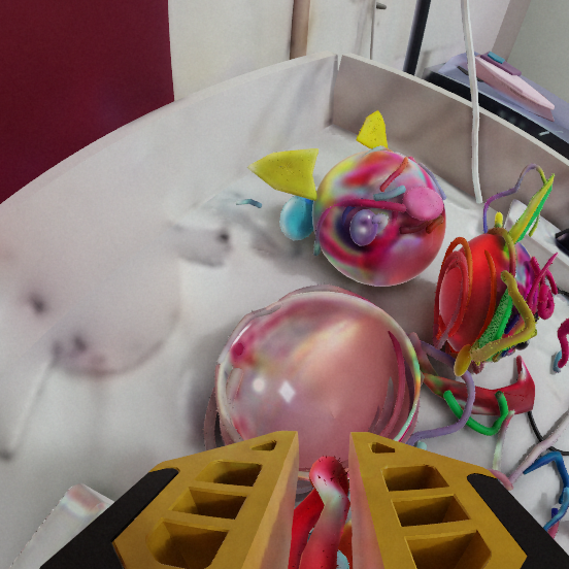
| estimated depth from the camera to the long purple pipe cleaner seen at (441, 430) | 19.2 cm |
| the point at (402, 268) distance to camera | 23.2 cm |
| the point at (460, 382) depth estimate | 21.0 cm |
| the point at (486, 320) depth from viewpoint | 17.4 cm |
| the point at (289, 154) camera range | 25.2 cm |
